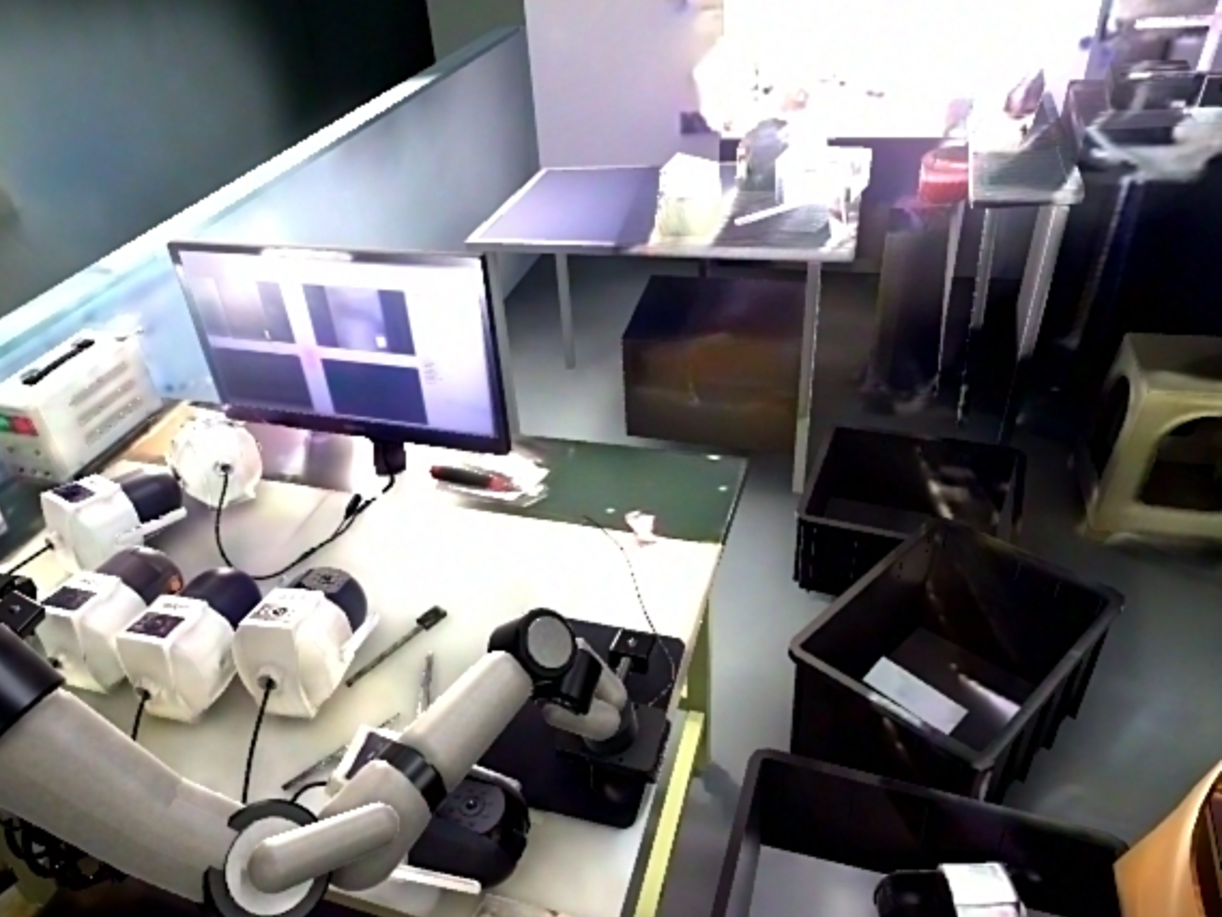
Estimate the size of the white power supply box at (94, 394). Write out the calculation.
Actual span ≈ 29.8 cm
Endpoints: (2, 454), (145, 362)
Span in pixels = √((145 − 2)² + (454 − 362)²) = 170 px
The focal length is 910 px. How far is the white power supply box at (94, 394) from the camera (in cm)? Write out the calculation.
Depth = focal length × actual span / span in pixels = 910 × 29.8 / 170 = 159.5 cm
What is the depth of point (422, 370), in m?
1.401
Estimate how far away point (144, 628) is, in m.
1.098
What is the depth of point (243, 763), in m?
1.087
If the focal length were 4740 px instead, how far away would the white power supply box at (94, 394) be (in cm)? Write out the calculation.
Depth = focal length × actual span / span in pixels = 4740 × 29.8 / 170 = 830.9 cm
